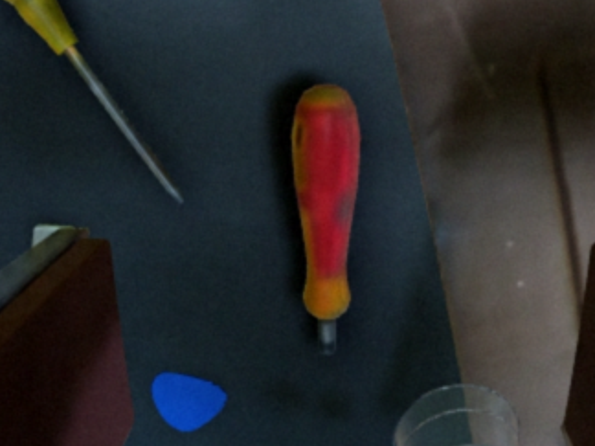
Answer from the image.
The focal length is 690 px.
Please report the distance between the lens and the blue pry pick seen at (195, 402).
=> Somewhere near 10 in.
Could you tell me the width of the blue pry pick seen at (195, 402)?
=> Around 1 in across.
